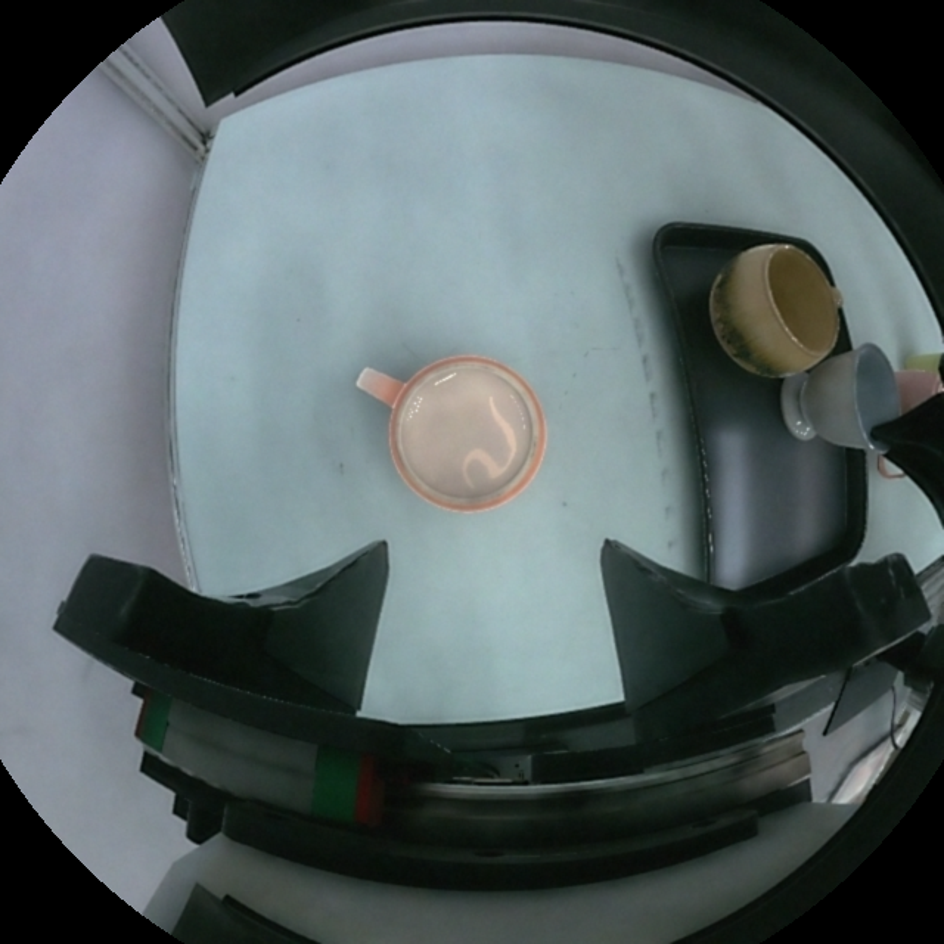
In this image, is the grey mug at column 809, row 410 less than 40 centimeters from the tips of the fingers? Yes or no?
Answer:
Yes.
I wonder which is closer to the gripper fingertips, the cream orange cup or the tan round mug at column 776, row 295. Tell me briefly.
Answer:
Should be the cream orange cup.
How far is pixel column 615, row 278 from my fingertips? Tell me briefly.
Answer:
About 24.5 centimeters from pixel column 615, row 278.
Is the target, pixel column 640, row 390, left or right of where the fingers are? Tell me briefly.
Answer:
Confirmed: right.
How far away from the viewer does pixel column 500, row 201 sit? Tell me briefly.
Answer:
26.3 centimeters, roughly.
